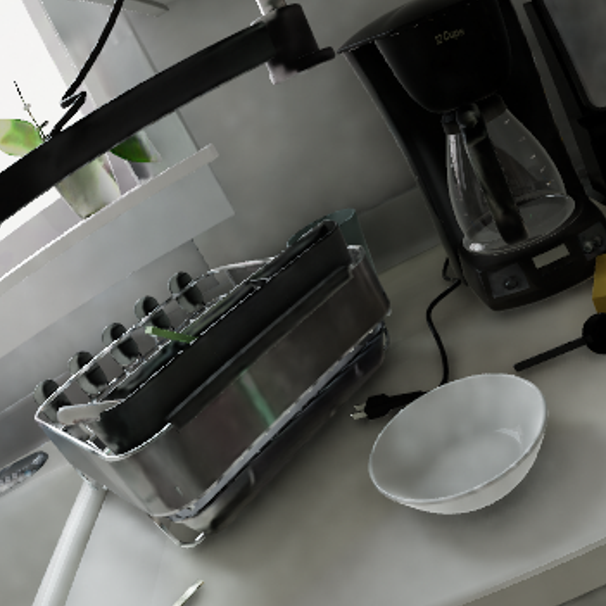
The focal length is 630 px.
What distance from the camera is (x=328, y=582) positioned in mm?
413

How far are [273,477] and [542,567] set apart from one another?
11.46 inches

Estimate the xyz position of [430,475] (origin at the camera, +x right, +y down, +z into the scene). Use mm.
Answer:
(93, 128, 450)

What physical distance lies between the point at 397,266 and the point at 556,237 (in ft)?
1.01

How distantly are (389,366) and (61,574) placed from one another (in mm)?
409

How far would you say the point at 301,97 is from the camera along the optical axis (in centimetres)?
85.0

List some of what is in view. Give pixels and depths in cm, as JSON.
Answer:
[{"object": "dish rack", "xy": [277, 356], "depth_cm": 52.9}]

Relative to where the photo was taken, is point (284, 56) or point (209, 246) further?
point (209, 246)

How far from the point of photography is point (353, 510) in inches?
18.53

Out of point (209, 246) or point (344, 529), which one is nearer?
point (344, 529)

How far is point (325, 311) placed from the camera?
56.0 centimetres

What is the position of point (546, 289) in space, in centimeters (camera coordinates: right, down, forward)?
(23.6, -1.6, 58.7)

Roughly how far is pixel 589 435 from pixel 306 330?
253 mm

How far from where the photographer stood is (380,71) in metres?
0.67

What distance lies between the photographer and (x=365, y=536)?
43.7 centimetres

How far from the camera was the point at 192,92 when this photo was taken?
1.013 feet

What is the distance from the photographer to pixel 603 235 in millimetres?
586
